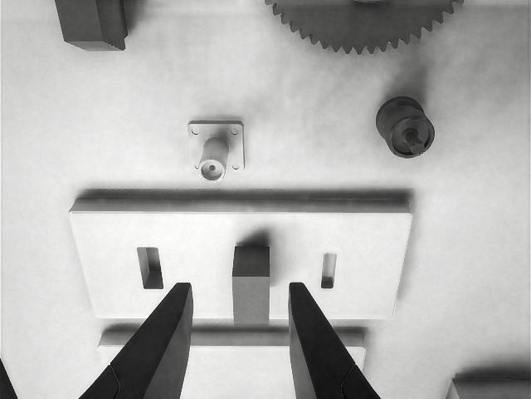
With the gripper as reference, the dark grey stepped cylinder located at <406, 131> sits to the right.
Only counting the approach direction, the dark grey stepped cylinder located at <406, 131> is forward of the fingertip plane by 0.025 m.
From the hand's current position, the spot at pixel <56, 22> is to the left.
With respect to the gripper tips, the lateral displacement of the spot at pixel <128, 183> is 0.040 m left.
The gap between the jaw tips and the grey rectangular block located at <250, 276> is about 0.014 m.
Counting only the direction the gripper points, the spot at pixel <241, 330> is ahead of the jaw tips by 0.035 m.
